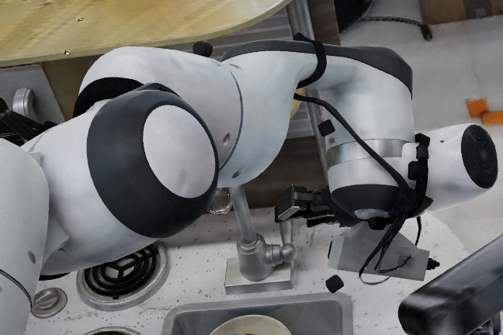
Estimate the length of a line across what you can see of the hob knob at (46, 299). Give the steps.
True span ≈ 3.5 cm
Opposite edges: (38, 308), (57, 290)
Apparent span = √((57 - 38)² + (308 - 290)²) = 26 px
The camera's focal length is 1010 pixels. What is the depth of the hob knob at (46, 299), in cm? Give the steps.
Distance = focal length × true span / apparent span = 1010 × 3.5 / 26 = 136.0 cm
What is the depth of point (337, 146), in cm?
104.8
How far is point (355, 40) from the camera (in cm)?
271.4
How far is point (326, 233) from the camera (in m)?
1.415
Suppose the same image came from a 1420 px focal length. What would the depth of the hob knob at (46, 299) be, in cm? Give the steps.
Distance = focal length × true span / apparent span = 1420 × 3.5 / 26 = 191.2 cm
